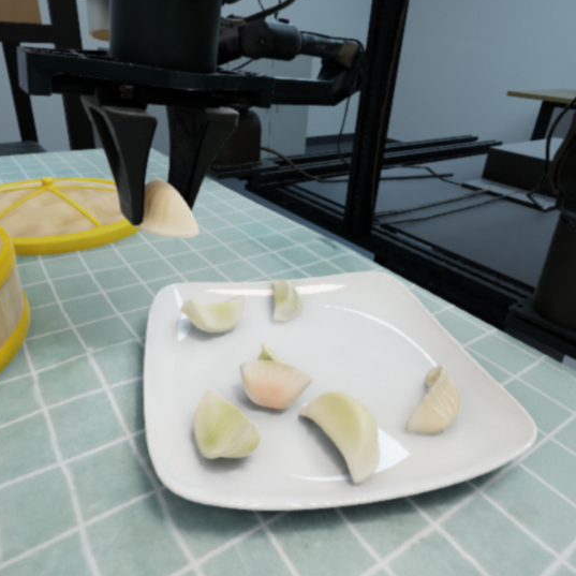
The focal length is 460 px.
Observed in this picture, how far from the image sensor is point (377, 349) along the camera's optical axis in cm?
37.5

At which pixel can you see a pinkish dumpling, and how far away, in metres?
(276, 390), 0.295 metres

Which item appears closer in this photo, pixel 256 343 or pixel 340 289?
pixel 256 343

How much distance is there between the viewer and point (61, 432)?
27.9 centimetres

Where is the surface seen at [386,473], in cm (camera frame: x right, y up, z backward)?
(5.6, -10.6, -26.8)

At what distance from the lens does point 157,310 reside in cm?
37.1

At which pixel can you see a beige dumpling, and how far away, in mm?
[162,219], 276 mm

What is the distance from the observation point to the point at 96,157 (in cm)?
88.0

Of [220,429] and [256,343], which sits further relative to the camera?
[256,343]

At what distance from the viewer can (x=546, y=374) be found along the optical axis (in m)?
0.37

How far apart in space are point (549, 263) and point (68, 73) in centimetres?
37.5

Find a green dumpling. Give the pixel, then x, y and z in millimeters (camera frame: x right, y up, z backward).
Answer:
[358,449], at (39, -89, -257)

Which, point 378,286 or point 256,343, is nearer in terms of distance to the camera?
point 256,343

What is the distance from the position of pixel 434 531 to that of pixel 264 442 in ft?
0.34

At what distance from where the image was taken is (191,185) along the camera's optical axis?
0.28m

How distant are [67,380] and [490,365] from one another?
1.061 ft

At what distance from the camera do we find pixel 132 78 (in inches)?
8.82

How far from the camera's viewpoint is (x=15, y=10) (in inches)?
51.90

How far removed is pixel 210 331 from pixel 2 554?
0.19m

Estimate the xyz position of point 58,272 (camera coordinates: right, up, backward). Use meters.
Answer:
(-0.235, 0.015, -0.461)
